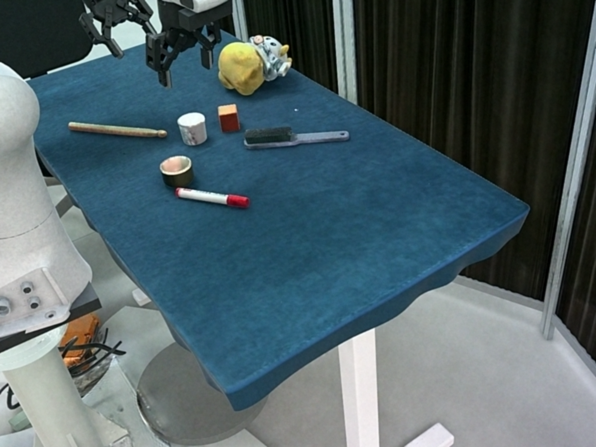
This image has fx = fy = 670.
[request] Note to self: check how much farther the wooden drumstick at pixel x=136, y=131 is from the camera than the red white marker at pixel x=181, y=193.
(A) 10 centimetres
(B) 20 centimetres
(C) 5 centimetres
[reply] B
[request] Which is nearer to us in this shot, point x=374, y=331 or the orange cube at pixel x=226, y=111?
(A) point x=374, y=331
(B) the orange cube at pixel x=226, y=111
[reply] A
[request] How far from the camera would you say point x=430, y=82 is?
(A) 740 centimetres
(B) 161 centimetres
(C) 345 centimetres
[reply] B
[request] How far away from the viewer does the white round container at pixel x=189, y=138 sit?
(A) 136 centimetres
(B) 65 centimetres
[reply] A
[request] How far is point x=575, y=286 from me, looking through this camera?
(A) 163 centimetres
(B) 94 centimetres
[reply] A
